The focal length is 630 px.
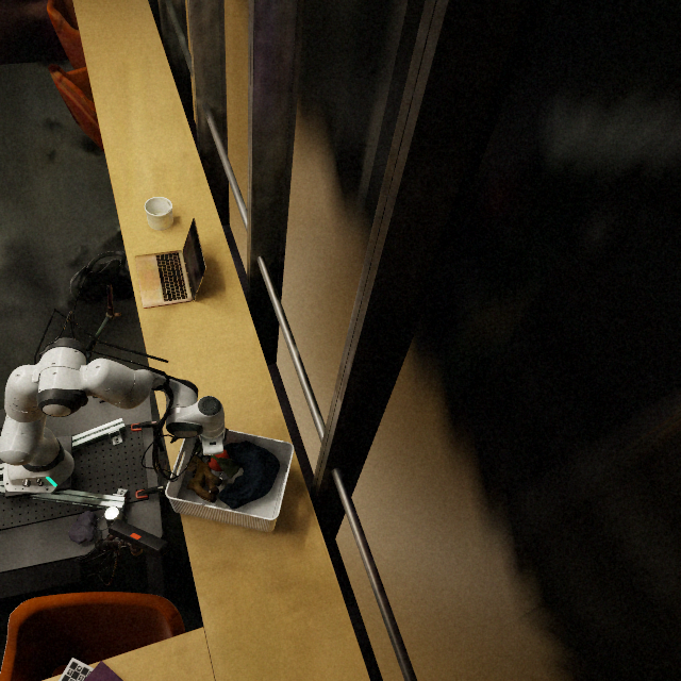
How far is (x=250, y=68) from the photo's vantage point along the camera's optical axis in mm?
1999

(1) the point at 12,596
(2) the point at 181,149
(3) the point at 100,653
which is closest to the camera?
(3) the point at 100,653

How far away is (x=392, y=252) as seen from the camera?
4.185 ft

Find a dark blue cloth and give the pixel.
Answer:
(266, 465)

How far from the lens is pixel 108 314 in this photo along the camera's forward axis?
2.445 meters

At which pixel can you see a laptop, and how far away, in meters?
(153, 268), 2.805 meters

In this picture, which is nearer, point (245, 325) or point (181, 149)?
point (245, 325)

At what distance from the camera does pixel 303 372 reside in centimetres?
238.9

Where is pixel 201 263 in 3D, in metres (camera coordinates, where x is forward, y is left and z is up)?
(2.637, 0.586, 0.325)

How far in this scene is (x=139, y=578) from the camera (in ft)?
9.096

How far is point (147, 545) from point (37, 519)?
766 mm

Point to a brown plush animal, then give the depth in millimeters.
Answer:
[209,478], 2219 millimeters

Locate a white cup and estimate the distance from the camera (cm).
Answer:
(161,208), 299.1 cm

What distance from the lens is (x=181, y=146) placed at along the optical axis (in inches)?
130.35

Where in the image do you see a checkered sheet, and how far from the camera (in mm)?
[83,671], 1898 mm

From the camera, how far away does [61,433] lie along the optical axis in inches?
91.00

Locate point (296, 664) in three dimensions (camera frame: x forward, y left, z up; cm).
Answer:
(198.5, 14.0, -102.9)

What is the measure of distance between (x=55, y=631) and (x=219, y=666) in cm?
58.9

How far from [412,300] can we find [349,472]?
1.008m

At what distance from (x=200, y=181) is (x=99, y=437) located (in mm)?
1482

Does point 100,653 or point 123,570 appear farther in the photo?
point 123,570

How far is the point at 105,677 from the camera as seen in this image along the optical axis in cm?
189.4
